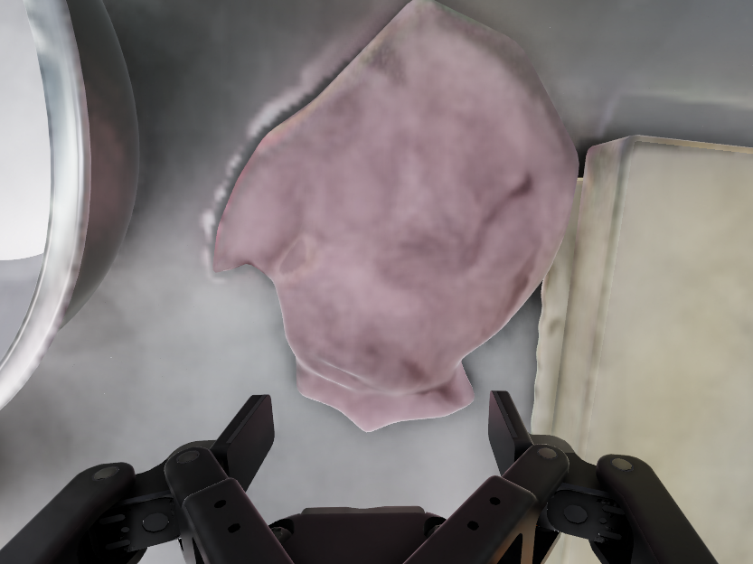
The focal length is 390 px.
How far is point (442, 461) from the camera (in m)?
0.20
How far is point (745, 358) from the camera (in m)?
0.14
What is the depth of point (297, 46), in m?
0.15
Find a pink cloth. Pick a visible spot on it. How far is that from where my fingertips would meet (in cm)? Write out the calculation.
Where the fingertips would meet: pixel (383, 399), depth ≈ 17.0 cm
Pink cloth: pixel (361, 210), depth ≈ 14.6 cm
Forward = object depth - fingertip depth = 14.6 - 17.0 = -2.4 cm
Right of the fingertips ≈ -0.6 cm
Down from the fingertips ≈ -7.7 cm
Straight-line distance = sqrt(forward^2 + right^2 + down^2) = sqrt((-2.4)^2 + (-0.6)^2 + (-7.7)^2) = 8.1 cm
